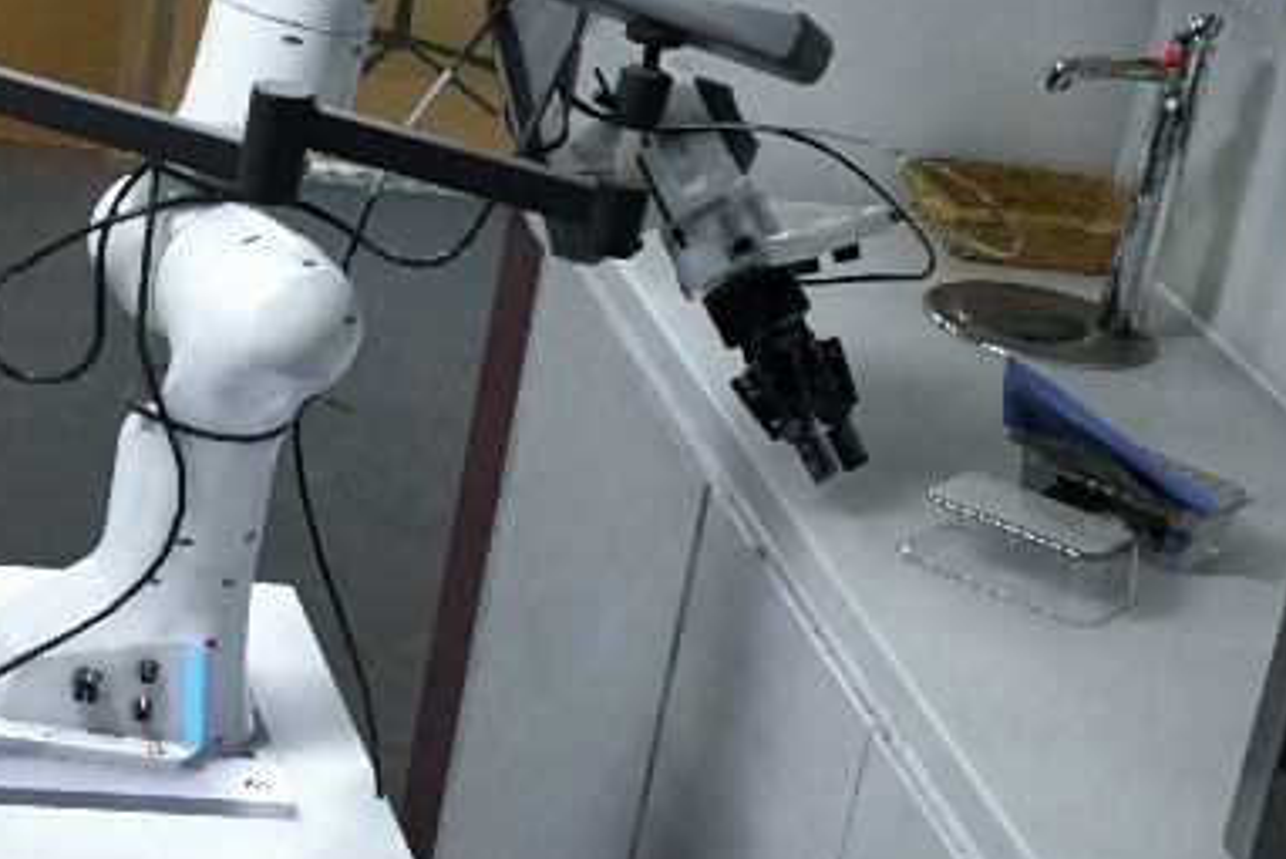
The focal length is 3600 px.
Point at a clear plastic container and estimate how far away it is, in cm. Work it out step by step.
Position in the image: (981, 550)
Opposite edges: (919, 507), (1134, 591)
Apparent size = √((1134 − 919)² + (591 − 507)²) = 231 px
True size ≈ 17.2 cm
Distance from the camera = focal length × true size ÷ apparent size = 3600 × 17.2 ÷ 231 = 268.1 cm
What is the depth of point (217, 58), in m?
2.420
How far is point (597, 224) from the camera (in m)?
1.859
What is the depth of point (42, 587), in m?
2.576
